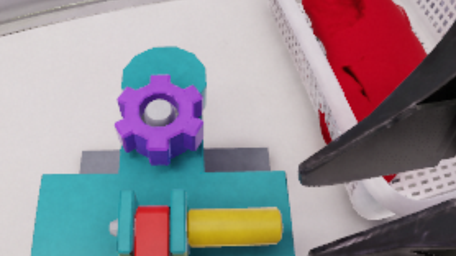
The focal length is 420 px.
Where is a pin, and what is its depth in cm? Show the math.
Pixel: (220, 224)
Edge pixels: (187, 228), (281, 225)
Apparent size = √((281 − 187)² + (228 − 225)²) = 94 px
Actual size ≈ 3.9 cm
Depth = focal length × actual size / apparent size = 420 × 3.9 / 94 = 17.4 cm
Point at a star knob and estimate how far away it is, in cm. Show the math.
Pixel: (184, 138)
Edge pixels: (159, 75), (159, 165)
Apparent size = 165 − 75 = 90 px
Actual size ≈ 4.9 cm
Depth = focal length × actual size / apparent size = 420 × 4.9 / 90 = 22.9 cm
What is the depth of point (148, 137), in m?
0.207
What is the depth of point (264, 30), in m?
0.463
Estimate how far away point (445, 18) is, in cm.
42.5
